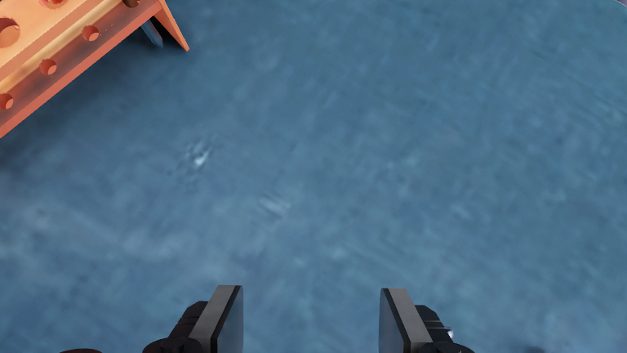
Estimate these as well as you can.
1. How far off is the spot at x=206, y=233 from whoever took this picture?
300mm
2. So how far away from us is the spot at x=572, y=70 in this picture?
322mm
3. At what distance from the camera does the spot at x=372, y=224 appear?
304mm
4. Determine the distance from the spot at x=206, y=233 to the spot at x=572, y=70.
243mm
5. What's the camera's distance to the spot at x=559, y=104?
318mm
